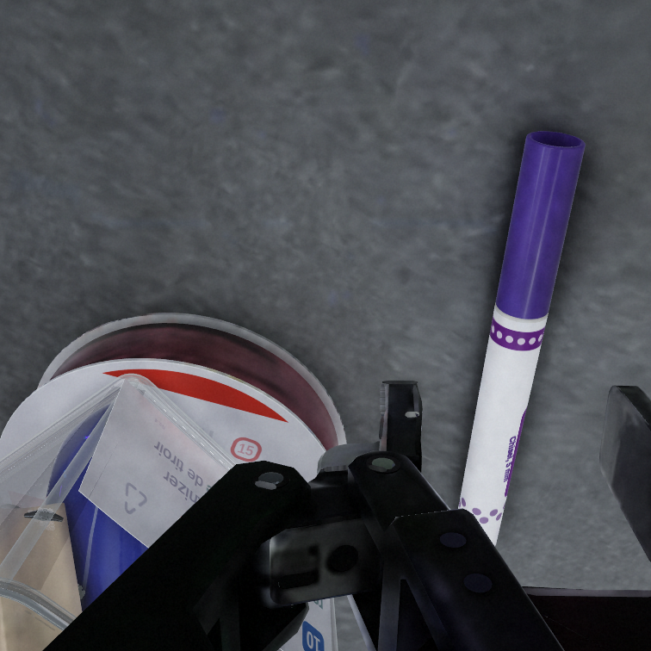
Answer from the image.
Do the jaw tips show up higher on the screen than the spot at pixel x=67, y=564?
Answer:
Yes.
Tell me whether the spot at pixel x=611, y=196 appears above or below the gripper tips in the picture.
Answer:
The spot at pixel x=611, y=196 appears above the gripper tips in the picture.
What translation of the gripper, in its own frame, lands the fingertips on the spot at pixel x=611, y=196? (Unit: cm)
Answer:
It's 2.9 cm right, 4.7 cm up and 3.6 cm forward.
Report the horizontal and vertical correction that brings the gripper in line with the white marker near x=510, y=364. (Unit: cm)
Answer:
Roughly 0.5 cm right and 0.3 cm up.
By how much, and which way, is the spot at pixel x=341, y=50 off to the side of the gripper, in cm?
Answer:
I'd say 3.9 cm left.
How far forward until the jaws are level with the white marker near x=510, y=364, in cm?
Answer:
3.0 cm along the approach axis.
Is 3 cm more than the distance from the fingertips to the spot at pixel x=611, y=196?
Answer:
no
